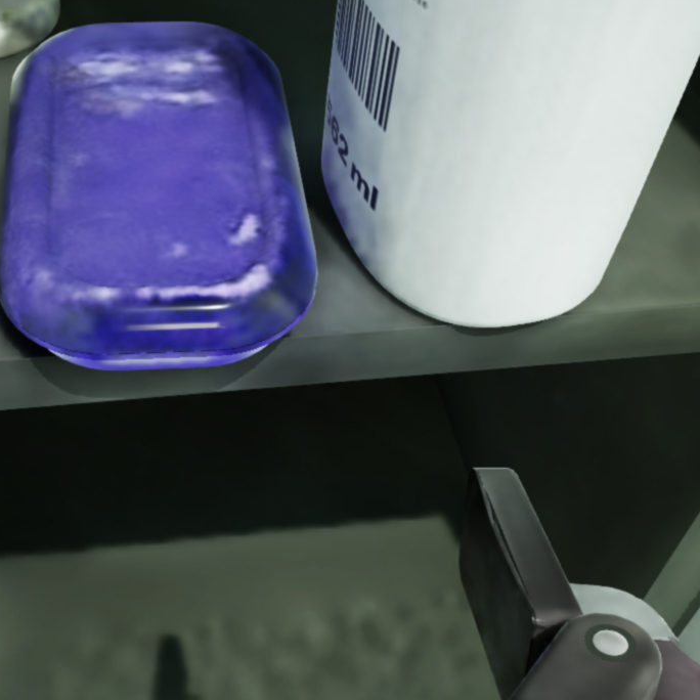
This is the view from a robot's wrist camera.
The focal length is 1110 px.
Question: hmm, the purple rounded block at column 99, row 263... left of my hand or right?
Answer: Left.

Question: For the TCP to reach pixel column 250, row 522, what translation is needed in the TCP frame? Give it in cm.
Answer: 2.3 centimeters right, 19.5 centimeters down and 25.0 centimeters forward.

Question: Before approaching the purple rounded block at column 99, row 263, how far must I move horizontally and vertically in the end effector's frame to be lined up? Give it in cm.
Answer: 2.2 centimeters left and 1.9 centimeters up.

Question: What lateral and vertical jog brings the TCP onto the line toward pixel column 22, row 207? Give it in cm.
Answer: 4.0 centimeters left and 2.6 centimeters up.

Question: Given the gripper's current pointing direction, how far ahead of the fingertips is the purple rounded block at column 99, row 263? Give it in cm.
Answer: 4.9 centimeters.

